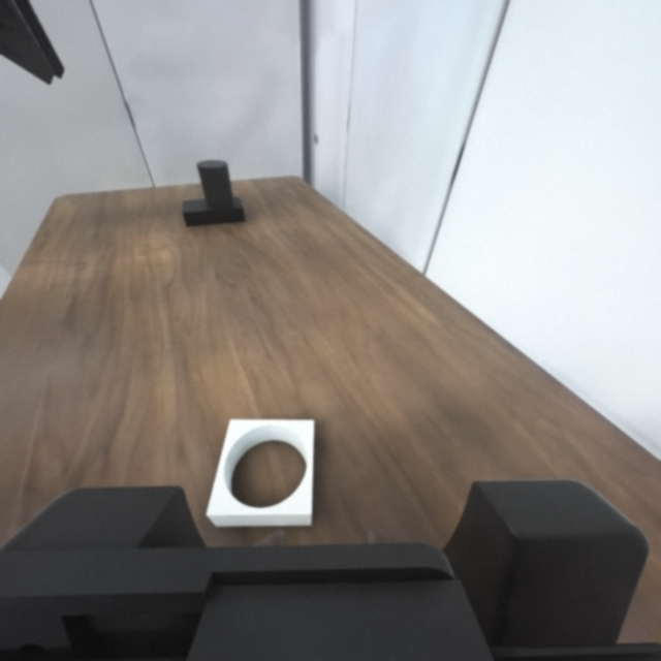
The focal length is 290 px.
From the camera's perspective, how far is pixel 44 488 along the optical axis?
9.01 inches

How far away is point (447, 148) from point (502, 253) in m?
0.166

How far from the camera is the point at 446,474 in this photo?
0.251 metres

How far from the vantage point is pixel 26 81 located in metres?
0.562

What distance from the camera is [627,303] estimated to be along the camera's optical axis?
26.5 cm

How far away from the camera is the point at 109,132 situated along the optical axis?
2.141 ft

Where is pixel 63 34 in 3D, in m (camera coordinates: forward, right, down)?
(0.544, -0.501, -0.556)

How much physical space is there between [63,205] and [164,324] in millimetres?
523

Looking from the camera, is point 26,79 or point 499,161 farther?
point 26,79

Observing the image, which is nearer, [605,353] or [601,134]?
[601,134]

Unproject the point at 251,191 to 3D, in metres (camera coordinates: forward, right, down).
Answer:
(0.749, -0.204, -0.359)

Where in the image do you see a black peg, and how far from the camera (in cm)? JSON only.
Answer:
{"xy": [217, 175], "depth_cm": 54.3}

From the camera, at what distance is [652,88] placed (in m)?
0.219

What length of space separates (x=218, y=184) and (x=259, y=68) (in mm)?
385

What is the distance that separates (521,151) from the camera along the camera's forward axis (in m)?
0.311

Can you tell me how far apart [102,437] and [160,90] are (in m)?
0.759

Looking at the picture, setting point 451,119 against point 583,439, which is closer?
point 583,439

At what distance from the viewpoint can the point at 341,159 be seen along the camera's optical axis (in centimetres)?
73.3
